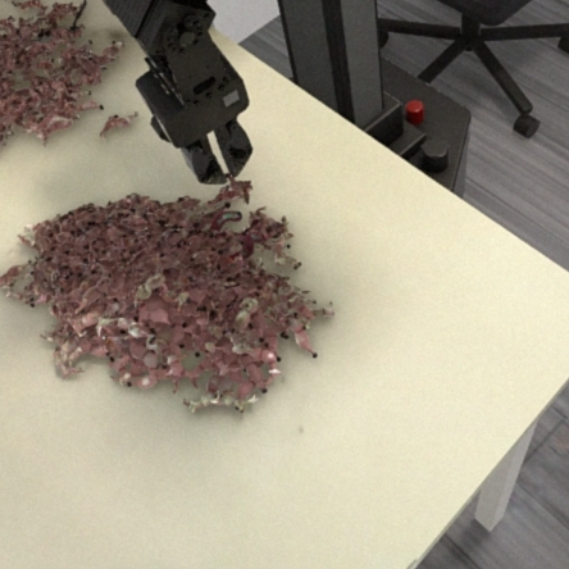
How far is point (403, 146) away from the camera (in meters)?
1.357

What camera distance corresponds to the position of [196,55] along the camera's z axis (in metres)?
0.535

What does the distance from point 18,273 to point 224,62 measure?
0.342 metres

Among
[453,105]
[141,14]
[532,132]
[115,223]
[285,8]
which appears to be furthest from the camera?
[532,132]

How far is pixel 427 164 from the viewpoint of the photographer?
1331 mm

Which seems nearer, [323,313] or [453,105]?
[323,313]

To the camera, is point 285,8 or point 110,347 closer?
point 110,347

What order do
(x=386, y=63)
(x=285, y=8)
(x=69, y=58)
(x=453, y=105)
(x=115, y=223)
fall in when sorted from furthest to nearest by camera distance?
(x=386, y=63)
(x=453, y=105)
(x=285, y=8)
(x=69, y=58)
(x=115, y=223)

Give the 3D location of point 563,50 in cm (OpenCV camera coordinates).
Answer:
(73.4, -61.6, 182.9)

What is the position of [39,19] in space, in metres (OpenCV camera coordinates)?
(-0.345, -0.372, 1.019)

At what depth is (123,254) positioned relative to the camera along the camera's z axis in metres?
0.717

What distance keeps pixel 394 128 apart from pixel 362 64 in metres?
0.191

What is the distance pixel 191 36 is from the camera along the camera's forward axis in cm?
51.2

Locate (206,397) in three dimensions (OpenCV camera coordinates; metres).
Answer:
(-0.071, 0.104, 0.659)

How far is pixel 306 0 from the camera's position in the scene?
109.1cm

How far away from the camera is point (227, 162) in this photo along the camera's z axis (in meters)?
0.743

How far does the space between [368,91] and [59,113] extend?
0.560 meters

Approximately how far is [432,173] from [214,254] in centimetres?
73.9

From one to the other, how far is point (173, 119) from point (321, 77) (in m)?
0.670

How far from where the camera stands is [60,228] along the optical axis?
773 mm

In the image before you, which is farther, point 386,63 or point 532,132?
point 532,132

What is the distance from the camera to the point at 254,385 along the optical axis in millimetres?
667

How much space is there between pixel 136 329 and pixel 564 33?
155.1cm
